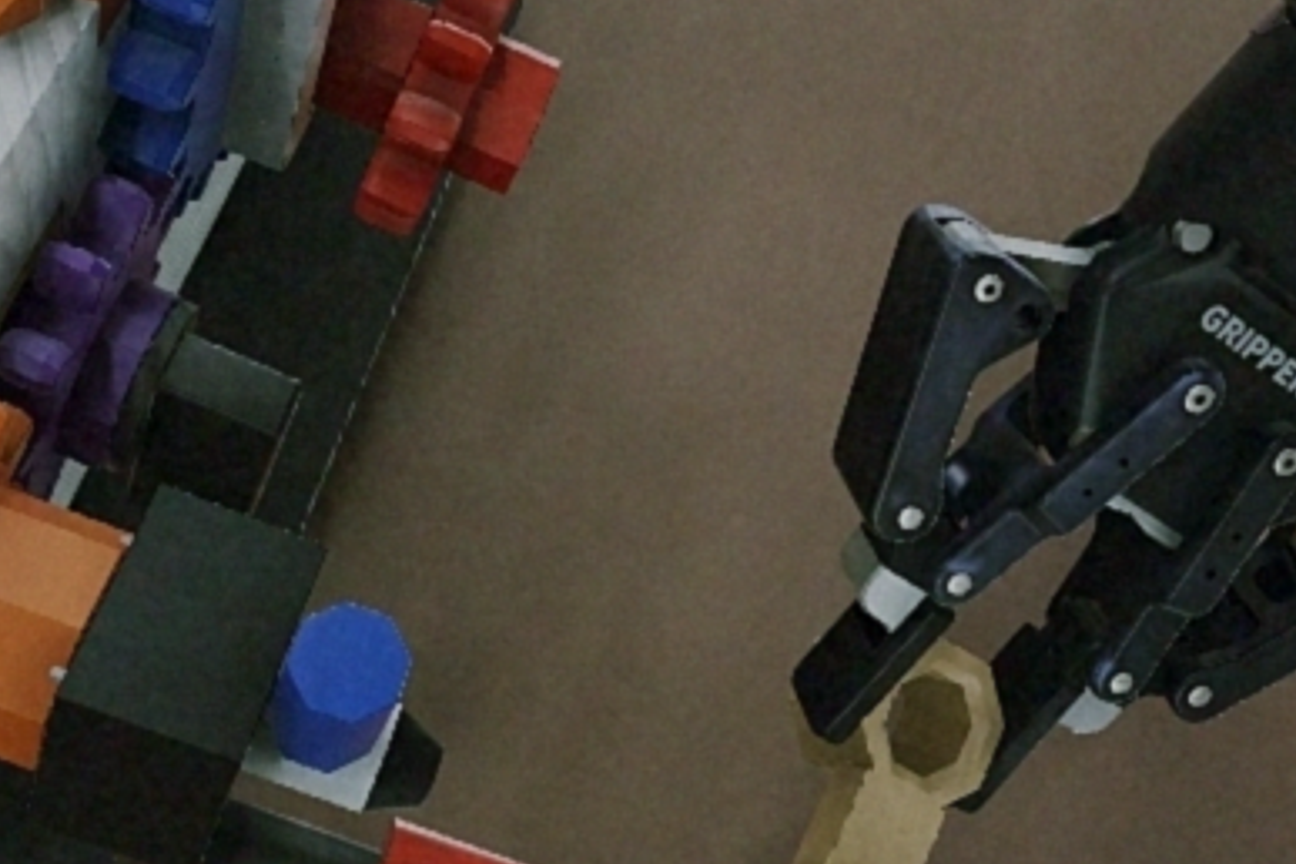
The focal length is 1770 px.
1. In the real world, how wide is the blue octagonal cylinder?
1.5 cm
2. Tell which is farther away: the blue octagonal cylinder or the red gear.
the red gear
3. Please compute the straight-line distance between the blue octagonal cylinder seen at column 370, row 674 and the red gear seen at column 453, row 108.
12.2 cm
